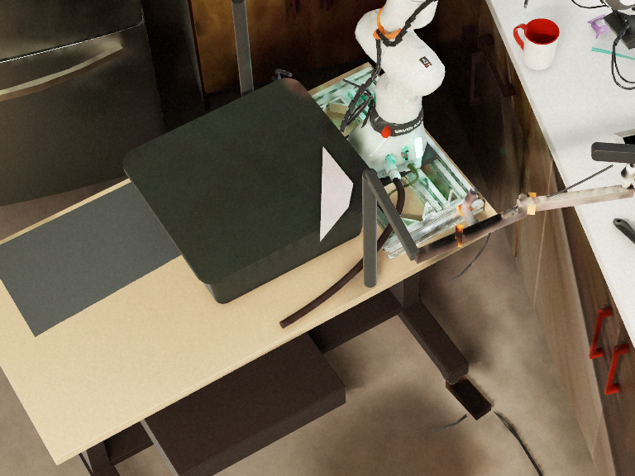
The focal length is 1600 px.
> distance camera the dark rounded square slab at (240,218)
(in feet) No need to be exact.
12 ft
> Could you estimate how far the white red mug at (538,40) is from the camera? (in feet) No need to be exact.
13 ft
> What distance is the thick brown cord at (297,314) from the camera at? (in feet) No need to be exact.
12 ft
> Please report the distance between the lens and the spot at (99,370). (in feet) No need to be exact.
12 ft
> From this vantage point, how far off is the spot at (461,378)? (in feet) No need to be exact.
15 ft
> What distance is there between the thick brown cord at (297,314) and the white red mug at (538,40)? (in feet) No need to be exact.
3 ft
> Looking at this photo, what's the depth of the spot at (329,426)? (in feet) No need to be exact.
15 ft
